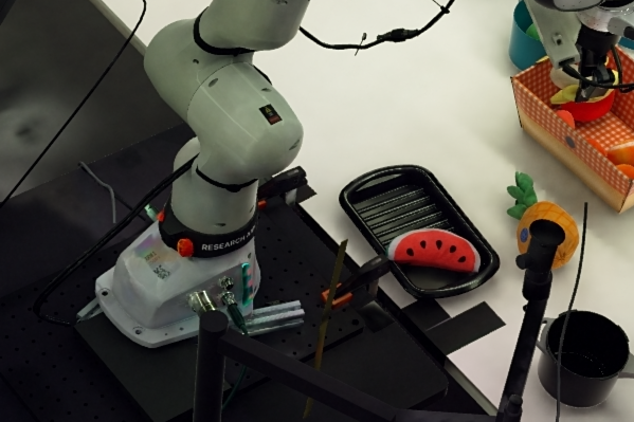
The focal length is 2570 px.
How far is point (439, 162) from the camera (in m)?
3.79
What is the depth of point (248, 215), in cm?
334.7
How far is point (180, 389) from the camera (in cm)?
333.8
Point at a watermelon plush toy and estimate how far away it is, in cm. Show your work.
Pixel: (438, 252)
Opposite edges: (390, 242), (479, 254)
Size in pixels = sqrt((479 - 390)^2 + (254 - 242)^2) = 90 px
Actual size: about 12.5 cm
Depth = focal length * actual size / size in pixels = 2570 * 12.5 / 90 = 356.9 cm
